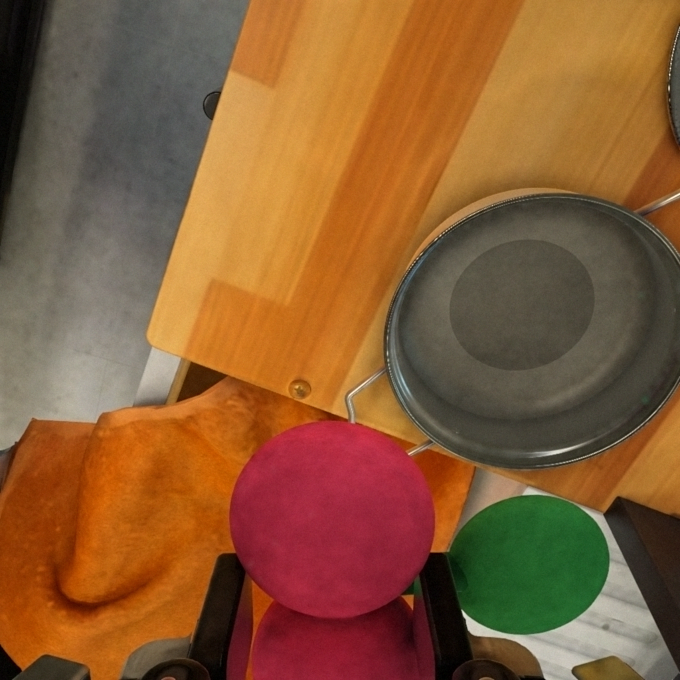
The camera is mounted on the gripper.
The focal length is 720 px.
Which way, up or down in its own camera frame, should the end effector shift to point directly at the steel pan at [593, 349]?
up
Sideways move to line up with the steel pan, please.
94 mm to the right
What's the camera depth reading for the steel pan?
265 mm
